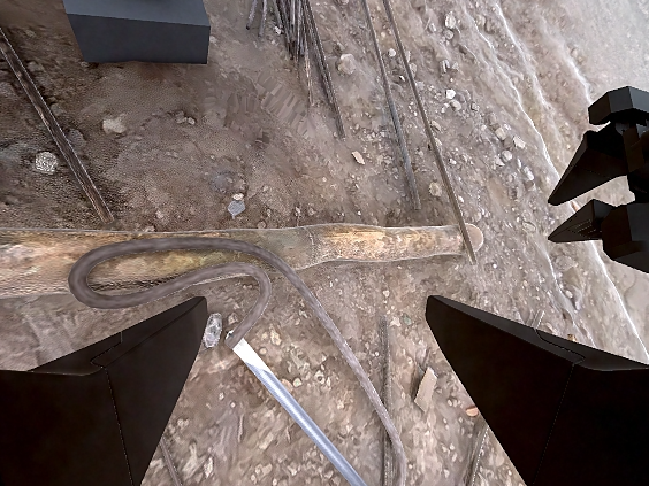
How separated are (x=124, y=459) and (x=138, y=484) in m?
0.011

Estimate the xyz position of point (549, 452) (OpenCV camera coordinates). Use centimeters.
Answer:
(4.9, 4.8, 7.0)

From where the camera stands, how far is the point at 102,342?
0.060m

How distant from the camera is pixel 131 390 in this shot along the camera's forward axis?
0.190 feet

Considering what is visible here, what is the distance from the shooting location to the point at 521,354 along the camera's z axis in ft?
0.246

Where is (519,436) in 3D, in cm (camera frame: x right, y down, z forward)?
(4.8, 4.9, 7.7)

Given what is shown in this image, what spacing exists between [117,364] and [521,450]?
0.327 feet

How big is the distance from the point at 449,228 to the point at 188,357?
43.7 centimetres

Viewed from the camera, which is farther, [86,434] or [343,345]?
[343,345]

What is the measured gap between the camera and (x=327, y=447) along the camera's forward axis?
0.925 feet

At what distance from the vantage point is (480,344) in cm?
8.7

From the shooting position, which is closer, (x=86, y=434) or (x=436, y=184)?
(x=86, y=434)

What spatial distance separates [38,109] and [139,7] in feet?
0.508

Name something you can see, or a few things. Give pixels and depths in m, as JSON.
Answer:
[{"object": "thin brown bar", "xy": [2, 45], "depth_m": 0.246}, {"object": "looped grey rod", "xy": [199, 276], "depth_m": 0.210}, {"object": "wooden pole", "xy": [32, 268], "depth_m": 0.152}]

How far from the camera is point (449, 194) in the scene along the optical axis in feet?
1.501

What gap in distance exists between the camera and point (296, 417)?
0.262 metres

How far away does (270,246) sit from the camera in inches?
10.23

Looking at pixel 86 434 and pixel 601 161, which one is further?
pixel 601 161
